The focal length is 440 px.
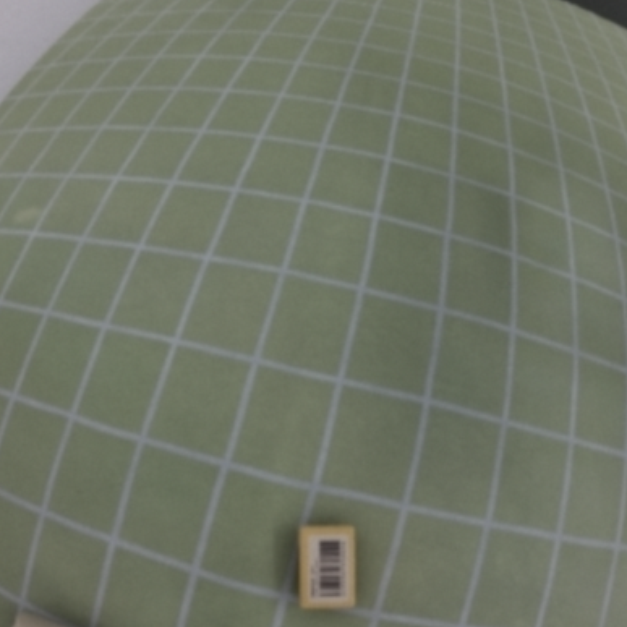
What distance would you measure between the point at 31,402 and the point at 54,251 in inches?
3.58

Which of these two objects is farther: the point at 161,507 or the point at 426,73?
the point at 426,73

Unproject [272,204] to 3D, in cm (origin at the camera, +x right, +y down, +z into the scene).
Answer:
(-2.2, -6.1, 24.1)

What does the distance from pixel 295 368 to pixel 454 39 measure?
13.69 inches

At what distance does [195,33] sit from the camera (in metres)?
0.338

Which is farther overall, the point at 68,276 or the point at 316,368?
the point at 68,276

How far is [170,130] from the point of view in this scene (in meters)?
0.272

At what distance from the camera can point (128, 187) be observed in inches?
9.77

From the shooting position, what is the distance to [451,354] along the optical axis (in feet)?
0.671

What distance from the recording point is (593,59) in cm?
37.1

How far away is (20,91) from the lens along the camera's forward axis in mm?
312

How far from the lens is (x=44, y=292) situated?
0.215 m

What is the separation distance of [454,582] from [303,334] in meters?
0.132

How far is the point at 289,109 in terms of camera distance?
0.281 m

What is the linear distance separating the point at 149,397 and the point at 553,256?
0.233m

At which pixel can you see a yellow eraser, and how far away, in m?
[334, 587], 0.145 m

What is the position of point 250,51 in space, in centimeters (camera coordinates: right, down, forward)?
(-4.8, -21.8, 31.9)

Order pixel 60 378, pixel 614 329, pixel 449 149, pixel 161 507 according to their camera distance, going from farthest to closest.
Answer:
pixel 449 149
pixel 614 329
pixel 60 378
pixel 161 507
